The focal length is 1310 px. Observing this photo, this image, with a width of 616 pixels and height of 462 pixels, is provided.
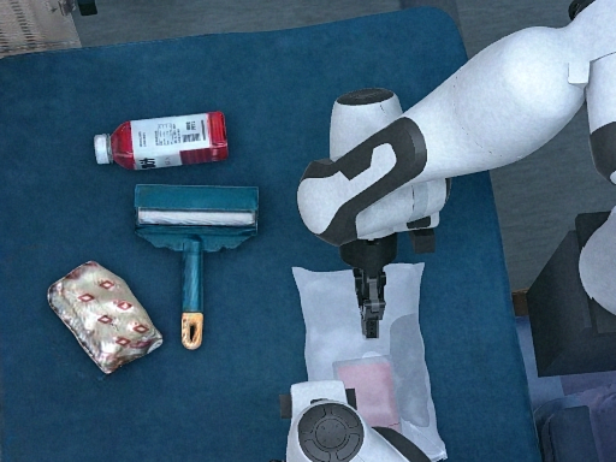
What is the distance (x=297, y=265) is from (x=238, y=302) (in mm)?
97

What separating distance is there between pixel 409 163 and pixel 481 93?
0.411 feet

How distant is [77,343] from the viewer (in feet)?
5.807

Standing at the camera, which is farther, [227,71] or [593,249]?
[227,71]

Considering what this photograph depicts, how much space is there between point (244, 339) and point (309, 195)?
1.225ft

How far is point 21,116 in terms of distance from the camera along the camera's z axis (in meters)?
1.870

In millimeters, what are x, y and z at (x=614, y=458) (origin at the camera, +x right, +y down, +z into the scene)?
(428, 319, 1833)

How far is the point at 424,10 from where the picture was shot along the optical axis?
1.935 meters

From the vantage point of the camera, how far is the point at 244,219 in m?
1.788

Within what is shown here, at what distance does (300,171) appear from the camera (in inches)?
72.94

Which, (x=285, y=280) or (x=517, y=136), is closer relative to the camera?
(x=517, y=136)

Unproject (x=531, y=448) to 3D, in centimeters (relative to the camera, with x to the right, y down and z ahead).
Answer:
(29.6, 28.8, 174.0)

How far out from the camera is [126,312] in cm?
174.8

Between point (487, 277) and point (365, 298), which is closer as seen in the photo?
point (365, 298)

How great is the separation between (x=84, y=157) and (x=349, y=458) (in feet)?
2.293

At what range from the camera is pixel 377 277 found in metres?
1.642

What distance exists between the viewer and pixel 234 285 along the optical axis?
70.84 inches
